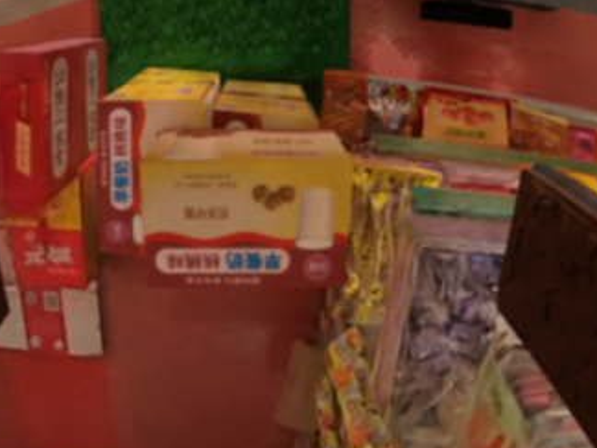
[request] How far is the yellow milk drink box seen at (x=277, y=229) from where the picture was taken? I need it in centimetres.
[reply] 71.3 centimetres
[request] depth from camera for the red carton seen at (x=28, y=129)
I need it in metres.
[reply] 0.823 metres
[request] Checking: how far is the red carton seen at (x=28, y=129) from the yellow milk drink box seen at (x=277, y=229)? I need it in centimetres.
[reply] 45.7 centimetres
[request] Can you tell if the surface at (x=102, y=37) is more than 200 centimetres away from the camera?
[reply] No
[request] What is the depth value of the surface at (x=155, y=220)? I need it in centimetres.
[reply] 69.6 centimetres
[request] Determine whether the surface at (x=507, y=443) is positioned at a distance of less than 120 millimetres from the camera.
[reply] No
